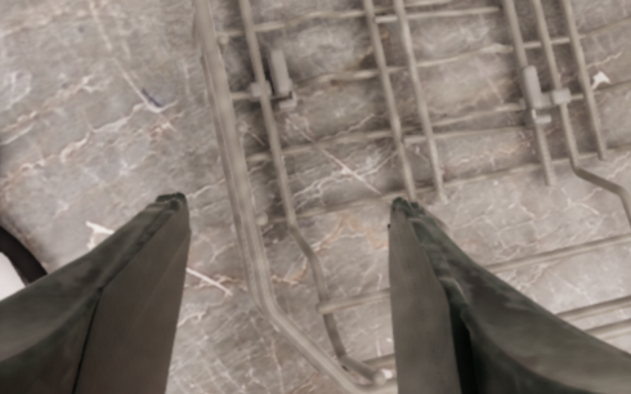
the spot at pixel (58, 83) camera range: 297 mm
the spot at pixel (444, 243) distance to camera: 119 mm
the spot at pixel (577, 367) camera depth: 70 mm
camera-to-spot at pixel (366, 3) distance: 316 mm
estimated depth of the spot at pixel (480, 59): 338 mm
the spot at pixel (307, 119) z-depth: 318 mm
the spot at pixel (545, 27) z-depth: 334 mm
